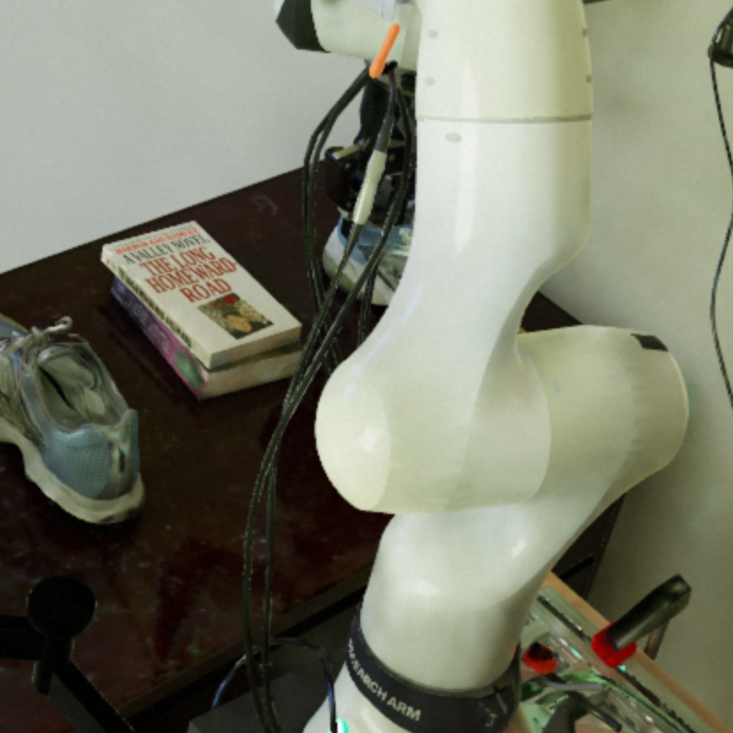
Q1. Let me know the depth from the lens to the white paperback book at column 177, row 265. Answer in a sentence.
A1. The white paperback book at column 177, row 265 sits about 1.91 m away.

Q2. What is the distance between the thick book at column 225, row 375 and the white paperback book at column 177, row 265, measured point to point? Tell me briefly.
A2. About 0.14 m apart.

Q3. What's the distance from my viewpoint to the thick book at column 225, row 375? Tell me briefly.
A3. 1.83 m, roughly.

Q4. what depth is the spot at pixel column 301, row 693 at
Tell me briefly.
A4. Looks like 1.54 m.

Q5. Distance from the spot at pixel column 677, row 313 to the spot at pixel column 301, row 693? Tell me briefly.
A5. Around 0.67 m.

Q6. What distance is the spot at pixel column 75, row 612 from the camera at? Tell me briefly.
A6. I'd say 1.19 m.

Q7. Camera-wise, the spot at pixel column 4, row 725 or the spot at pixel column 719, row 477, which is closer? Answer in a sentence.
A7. The nearer one is the spot at pixel column 4, row 725.

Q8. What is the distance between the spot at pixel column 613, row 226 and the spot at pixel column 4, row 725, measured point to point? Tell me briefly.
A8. Looks like 0.85 m.

